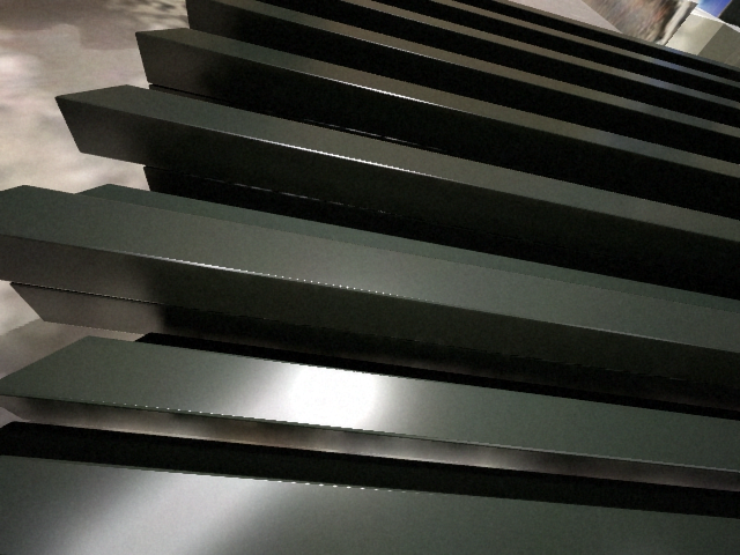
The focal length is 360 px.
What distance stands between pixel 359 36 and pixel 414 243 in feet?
0.215

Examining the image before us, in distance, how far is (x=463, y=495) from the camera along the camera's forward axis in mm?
42

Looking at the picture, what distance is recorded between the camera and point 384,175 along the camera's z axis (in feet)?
0.207

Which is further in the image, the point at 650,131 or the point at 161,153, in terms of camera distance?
the point at 650,131

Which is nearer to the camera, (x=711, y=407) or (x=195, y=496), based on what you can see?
(x=195, y=496)

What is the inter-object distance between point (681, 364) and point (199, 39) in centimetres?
10.7

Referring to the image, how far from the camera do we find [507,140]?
86 millimetres

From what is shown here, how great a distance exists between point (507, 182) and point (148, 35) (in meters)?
0.076

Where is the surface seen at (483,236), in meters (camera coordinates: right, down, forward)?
(0.023, -0.008, 0.074)

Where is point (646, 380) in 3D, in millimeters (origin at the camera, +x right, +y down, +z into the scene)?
(47, 17, 61)

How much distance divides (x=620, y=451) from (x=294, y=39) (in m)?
0.112

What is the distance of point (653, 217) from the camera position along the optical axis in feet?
0.231

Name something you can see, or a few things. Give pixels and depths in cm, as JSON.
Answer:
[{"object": "dark moulding strip", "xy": [614, 327], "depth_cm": 5.0}]

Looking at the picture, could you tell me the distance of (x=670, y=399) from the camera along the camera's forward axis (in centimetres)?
6.7

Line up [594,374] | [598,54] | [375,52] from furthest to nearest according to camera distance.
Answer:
[598,54]
[375,52]
[594,374]

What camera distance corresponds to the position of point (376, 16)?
0.373 feet

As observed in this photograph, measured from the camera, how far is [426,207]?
6.8 cm

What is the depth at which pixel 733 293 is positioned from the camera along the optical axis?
8.5 centimetres
